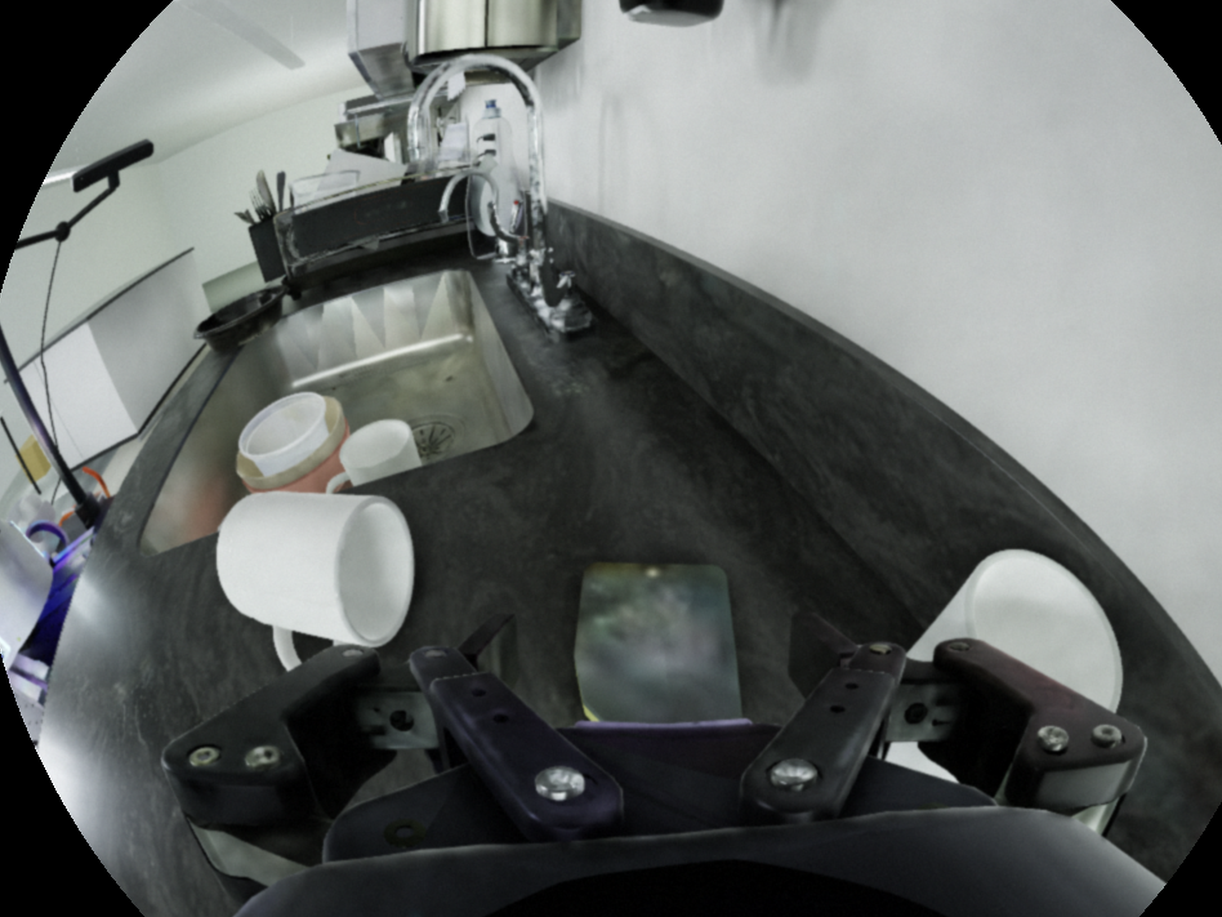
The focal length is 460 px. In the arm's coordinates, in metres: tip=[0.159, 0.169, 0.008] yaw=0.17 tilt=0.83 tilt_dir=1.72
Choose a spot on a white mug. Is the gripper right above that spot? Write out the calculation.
White mug: pixel (270, 556)
Spot straight below the gripper: (647, 684)
Error right in the picture ≈ -0.163 m
Error up in the picture ≈ 0.018 m
Picture right, in the arm's axes = (cos(yaw), sin(yaw)) = (cos(0.17), sin(0.17)) = (0.986, 0.169)
Picture up, in the arm's axes = (-sin(yaw), cos(yaw)) = (-0.169, 0.986)
Move = error right · picture right + error up · picture up = -0.163 · (0.986, 0.169) + 0.018 · (-0.169, 0.986) = (-0.164, -0.010) m
Goal = tip + move = (0.159, 0.169) + (-0.164, -0.010) = (-0.005, 0.159) m
Length of the move = √((-0.164)² + (-0.010)²) = 0.164 m
Lined up (within 0.02 m)? 0.164 ≥ 0.02, so no
